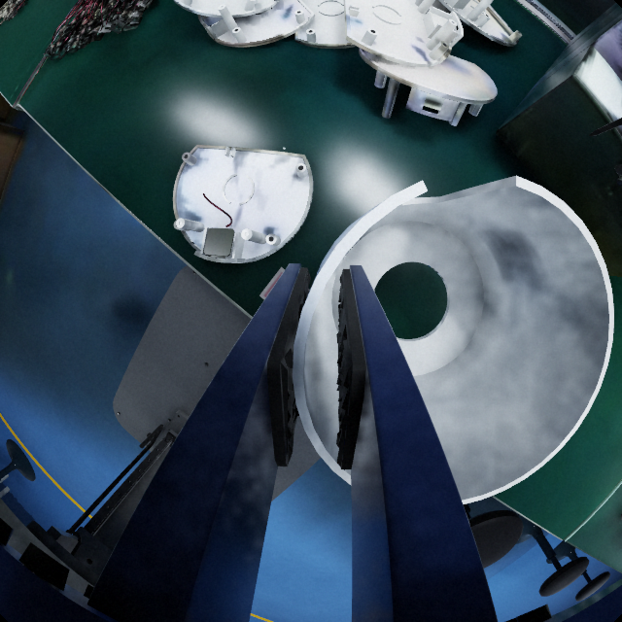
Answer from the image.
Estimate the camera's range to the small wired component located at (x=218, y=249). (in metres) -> It's roughly 0.149 m from the lens.
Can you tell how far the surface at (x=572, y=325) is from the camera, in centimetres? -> It's 6.0 cm away.
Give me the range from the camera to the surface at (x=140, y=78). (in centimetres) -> About 14.8 cm.
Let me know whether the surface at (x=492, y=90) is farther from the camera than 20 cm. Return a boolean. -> false
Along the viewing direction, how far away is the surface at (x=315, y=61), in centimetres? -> Roughly 14.2 cm from the viewpoint.
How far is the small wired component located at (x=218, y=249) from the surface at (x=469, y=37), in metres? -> Best guess: 0.230 m.
